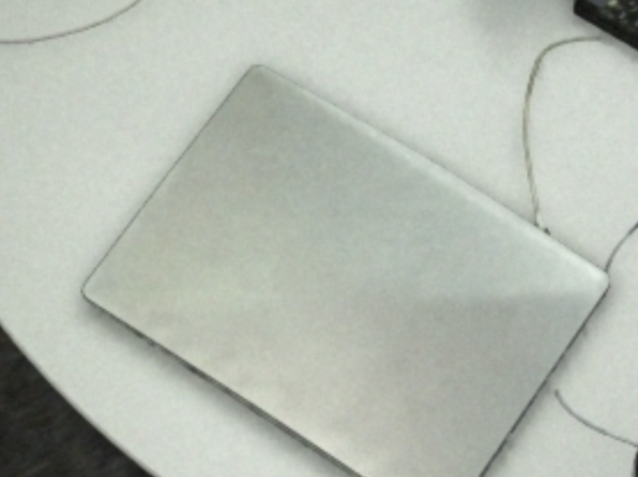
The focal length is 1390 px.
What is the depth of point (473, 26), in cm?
107.0
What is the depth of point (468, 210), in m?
1.007
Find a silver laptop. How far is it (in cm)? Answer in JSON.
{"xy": [346, 300], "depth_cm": 98.5}
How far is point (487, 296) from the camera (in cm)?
98.7
